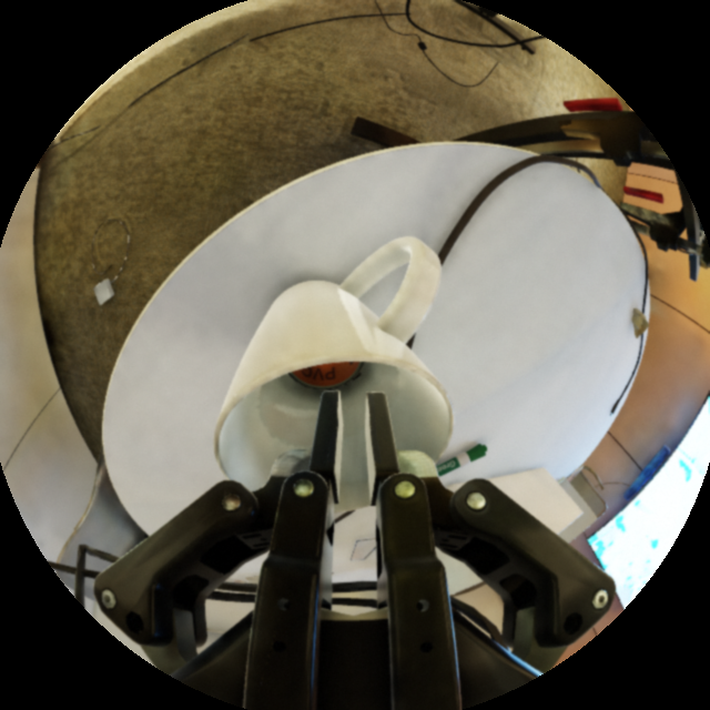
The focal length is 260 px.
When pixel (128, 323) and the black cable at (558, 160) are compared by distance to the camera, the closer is the black cable at (558, 160).
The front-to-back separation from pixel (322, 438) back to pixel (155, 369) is 0.082 m.
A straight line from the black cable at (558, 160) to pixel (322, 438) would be 0.243 m long.
